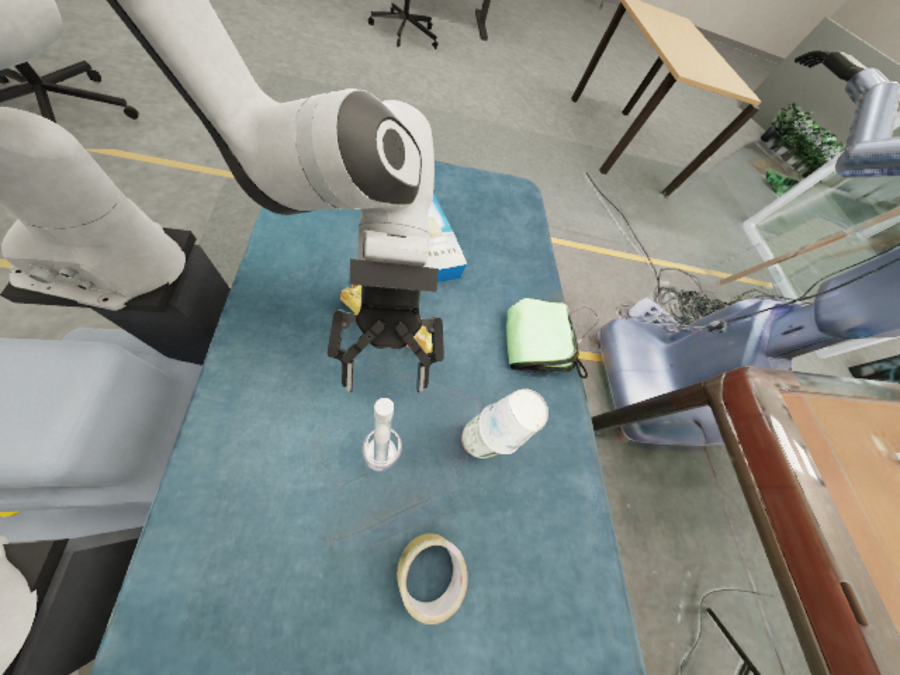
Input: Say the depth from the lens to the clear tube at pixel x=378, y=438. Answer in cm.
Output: 37.4 cm
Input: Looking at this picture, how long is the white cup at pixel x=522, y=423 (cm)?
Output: 10.4 cm
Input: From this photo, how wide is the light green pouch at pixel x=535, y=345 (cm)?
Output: 15.2 cm
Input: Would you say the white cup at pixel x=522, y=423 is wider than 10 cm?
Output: no
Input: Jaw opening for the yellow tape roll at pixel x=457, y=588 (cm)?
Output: 9.3 cm
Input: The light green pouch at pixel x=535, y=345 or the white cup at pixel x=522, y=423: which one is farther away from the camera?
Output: the light green pouch
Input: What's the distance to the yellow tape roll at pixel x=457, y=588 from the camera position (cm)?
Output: 41.6 cm
